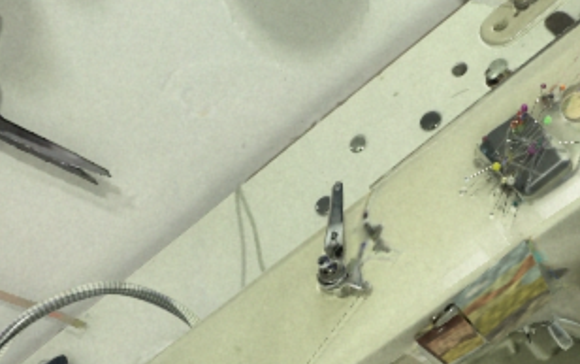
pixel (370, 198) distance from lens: 38.0 cm
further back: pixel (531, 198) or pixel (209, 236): Pixel (209, 236)
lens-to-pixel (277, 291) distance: 37.9 cm
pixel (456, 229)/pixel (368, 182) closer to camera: Pixel (456, 229)
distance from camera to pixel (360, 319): 34.5 cm
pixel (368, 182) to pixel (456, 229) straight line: 32.3 cm
